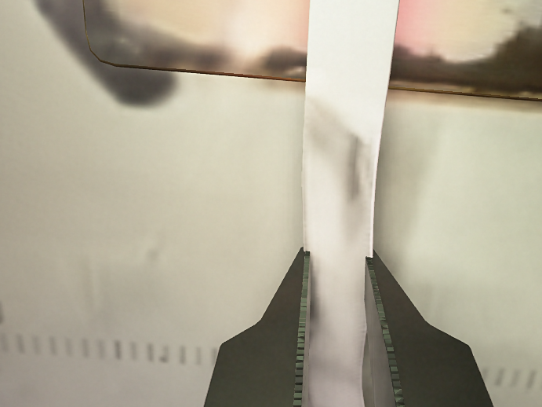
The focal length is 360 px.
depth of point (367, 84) approx. 6.8 cm
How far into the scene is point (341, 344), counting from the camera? approx. 8.8 cm
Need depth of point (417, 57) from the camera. approx. 8.6 cm
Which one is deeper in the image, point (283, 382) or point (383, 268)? point (383, 268)
